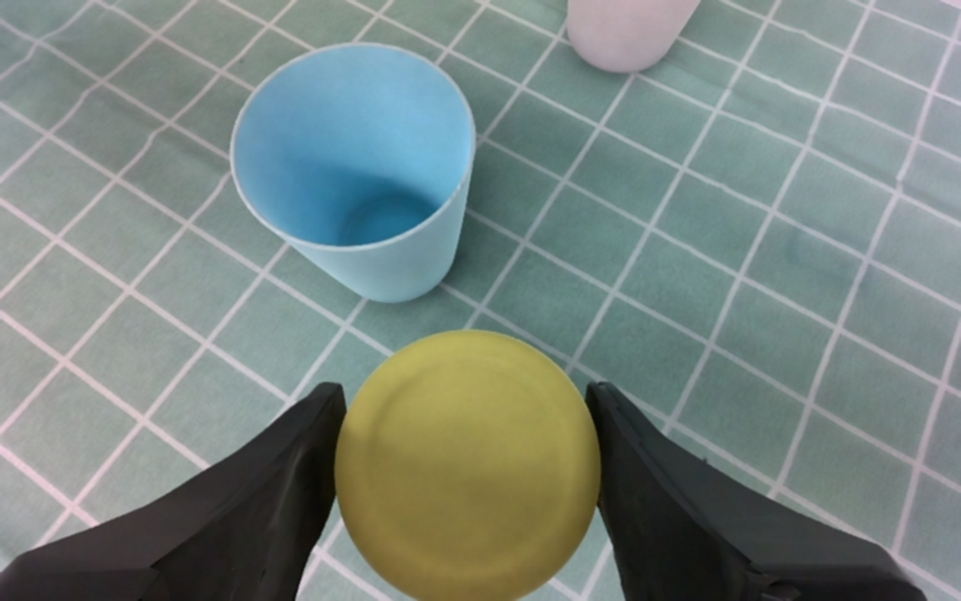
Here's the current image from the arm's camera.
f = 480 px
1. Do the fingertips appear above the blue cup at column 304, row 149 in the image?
No.
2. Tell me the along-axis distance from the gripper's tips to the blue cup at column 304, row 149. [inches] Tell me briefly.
3 inches.
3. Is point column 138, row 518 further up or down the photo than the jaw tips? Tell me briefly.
Point column 138, row 518 is further down in the photo.
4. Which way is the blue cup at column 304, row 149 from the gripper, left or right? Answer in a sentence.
I'd say left.
